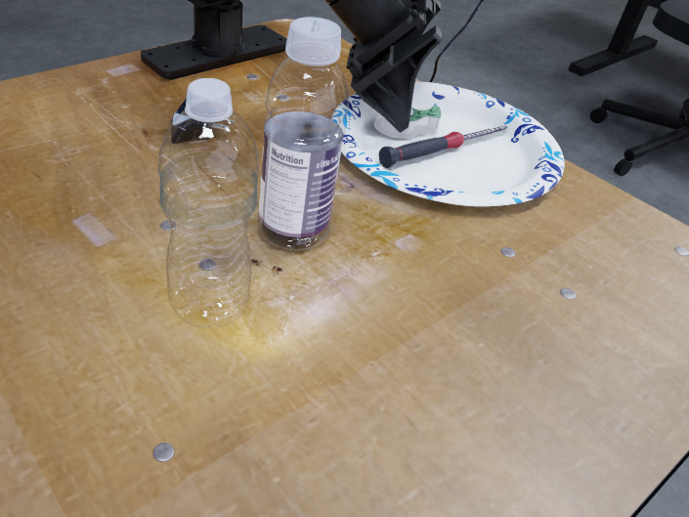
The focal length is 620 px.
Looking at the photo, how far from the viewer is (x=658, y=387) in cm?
49.6

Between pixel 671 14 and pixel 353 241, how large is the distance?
190.3 cm

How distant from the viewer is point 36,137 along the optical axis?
24.79 inches

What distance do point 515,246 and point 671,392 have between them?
0.580 ft

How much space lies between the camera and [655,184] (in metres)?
2.19

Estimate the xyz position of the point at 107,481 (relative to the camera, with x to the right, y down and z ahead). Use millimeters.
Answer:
(-144, 136, 370)

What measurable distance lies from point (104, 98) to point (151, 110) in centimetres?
6.3

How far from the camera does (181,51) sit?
79.3cm

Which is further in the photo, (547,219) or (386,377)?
(547,219)

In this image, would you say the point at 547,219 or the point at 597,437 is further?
the point at 547,219

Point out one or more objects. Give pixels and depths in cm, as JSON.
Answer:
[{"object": "green tape dispenser", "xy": [423, 121], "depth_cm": 71.7}, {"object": "clear bottle", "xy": [220, 174], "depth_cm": 37.6}]

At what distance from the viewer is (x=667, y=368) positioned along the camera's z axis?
1.679 ft

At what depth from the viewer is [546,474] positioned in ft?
1.39

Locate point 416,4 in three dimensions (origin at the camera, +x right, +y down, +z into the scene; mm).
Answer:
(72, -254, 630)

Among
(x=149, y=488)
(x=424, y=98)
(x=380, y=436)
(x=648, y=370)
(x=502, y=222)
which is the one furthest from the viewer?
(x=424, y=98)

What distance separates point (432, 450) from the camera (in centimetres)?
42.3

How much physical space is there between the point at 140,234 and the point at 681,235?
52.6cm

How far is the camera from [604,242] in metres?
0.63
